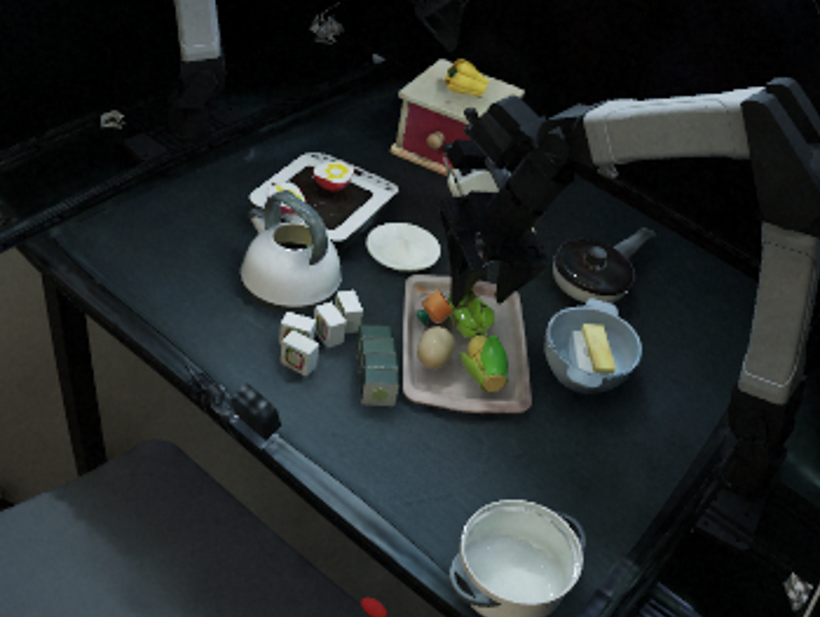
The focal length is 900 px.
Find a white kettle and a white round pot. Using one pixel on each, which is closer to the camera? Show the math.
White kettle: pixel (294, 280), depth ≈ 106.6 cm
White round pot: pixel (547, 550), depth ≈ 87.9 cm
Compare the depths: 87.9 < 106.6
Closer to the camera: white round pot
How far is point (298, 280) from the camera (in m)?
1.067
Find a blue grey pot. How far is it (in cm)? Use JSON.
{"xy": [619, 329], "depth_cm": 110.1}
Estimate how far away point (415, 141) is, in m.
1.364
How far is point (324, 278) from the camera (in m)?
1.085
